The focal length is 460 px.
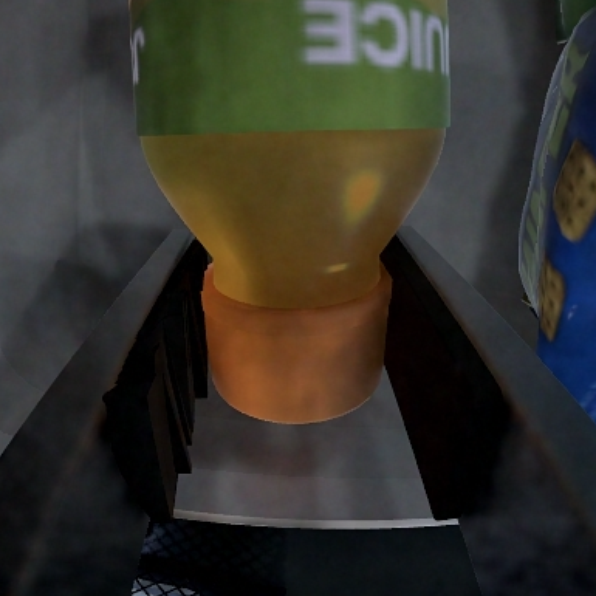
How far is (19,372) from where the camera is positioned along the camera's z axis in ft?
0.354

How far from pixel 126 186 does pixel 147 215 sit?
0.012 meters

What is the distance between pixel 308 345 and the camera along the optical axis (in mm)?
62

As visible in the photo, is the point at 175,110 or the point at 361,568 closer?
the point at 175,110

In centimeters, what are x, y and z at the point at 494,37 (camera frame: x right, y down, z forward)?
(6.7, -8.5, 12.7)

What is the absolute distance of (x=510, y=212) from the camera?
0.148 meters

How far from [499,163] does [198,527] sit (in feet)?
0.678

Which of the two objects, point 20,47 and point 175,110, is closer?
point 175,110

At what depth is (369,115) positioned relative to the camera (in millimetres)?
44

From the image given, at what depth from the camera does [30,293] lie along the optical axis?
0.117 meters

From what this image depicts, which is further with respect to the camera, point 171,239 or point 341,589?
point 341,589

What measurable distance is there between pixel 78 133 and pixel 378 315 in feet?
0.381

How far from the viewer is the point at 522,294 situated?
15.9cm

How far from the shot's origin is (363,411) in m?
0.122

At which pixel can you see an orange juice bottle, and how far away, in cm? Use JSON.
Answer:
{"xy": [353, 47], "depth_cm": 4.1}

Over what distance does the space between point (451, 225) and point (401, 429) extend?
0.072 meters

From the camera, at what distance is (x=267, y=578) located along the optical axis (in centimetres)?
22.2

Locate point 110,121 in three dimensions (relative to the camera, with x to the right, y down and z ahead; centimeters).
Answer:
(-6.1, -5.7, 13.3)
